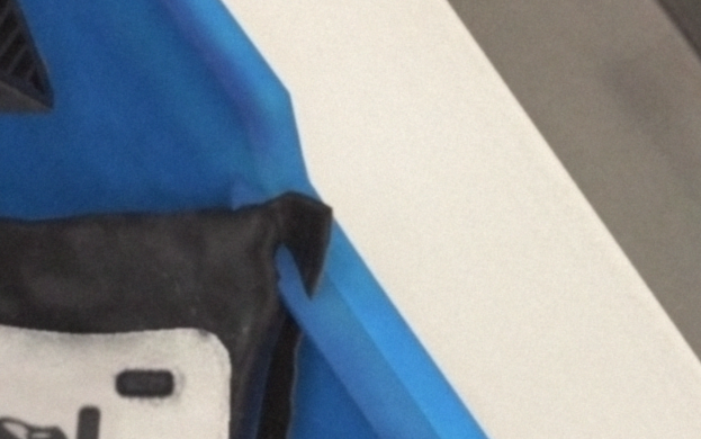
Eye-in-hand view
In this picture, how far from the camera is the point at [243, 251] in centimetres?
18.7 centimetres.

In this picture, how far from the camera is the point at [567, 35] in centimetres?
150.2 centimetres.

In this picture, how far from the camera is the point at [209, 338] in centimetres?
18.4 centimetres.

